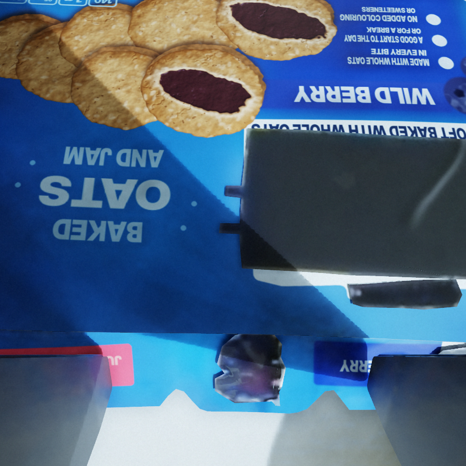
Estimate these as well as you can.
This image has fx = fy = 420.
(1) How much higher or lower than the tool line is the surface at (312, 298), as seen by the wrist camera? Use a full sentence.
Solution: The TCP, moving up or down in the tool frame to center on the surface at (312, 298), needs to go 0.7 inches up.
(2) If the gripper were to line up with the surface at (198, 220), would it shift left or right? Use a full sentence.
Solution: From the hand's current position, the surface at (198, 220) is to the left.
(3) need the TCP aimed at the surface at (198, 220), camera frame up or down? Use a full sentence.
Solution: Per the wrist feed, pointing the jaws at the surface at (198, 220) needs a move up.
(4) move needed by the fingertips to reach the surface at (297, 69), gripper frame
Use a full sentence.
Solution: The three-part move needed to put the fingertips on the surface at (297, 69) is 0.8 inches to the right, 2.8 inches up and 2.7 inches forward.
